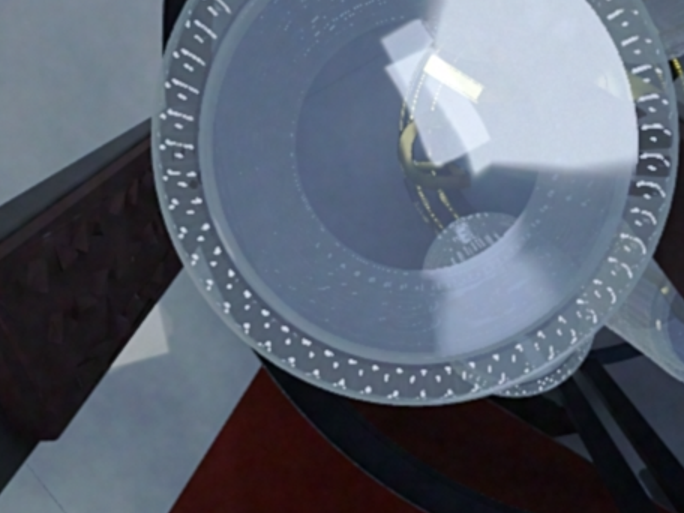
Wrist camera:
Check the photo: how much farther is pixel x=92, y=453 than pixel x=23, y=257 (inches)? 37.1 in
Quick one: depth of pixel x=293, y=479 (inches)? 25.8 in
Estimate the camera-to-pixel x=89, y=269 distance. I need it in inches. 2.6 in
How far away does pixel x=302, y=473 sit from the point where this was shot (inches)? 25.6 in
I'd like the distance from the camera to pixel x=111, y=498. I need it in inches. 39.9 in
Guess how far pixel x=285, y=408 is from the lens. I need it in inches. 25.1 in
